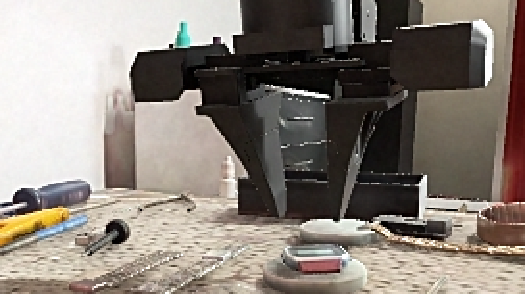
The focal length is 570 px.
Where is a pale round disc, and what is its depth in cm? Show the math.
Location: (354, 273)
Edges: (263, 276), (365, 279)
Size in pixels = √((365 - 263)² + (279 - 276)²) = 102 px
Real size ≈ 5.3 cm
Distance from the camera = focal length × real size / size in pixels = 570 × 5.3 / 102 = 29.6 cm
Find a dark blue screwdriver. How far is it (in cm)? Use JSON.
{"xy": [72, 191], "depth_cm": 55.2}
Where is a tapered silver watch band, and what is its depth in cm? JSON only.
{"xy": [150, 258], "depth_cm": 35.9}
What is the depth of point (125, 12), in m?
1.973
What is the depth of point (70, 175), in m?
1.825
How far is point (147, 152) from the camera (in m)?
1.880
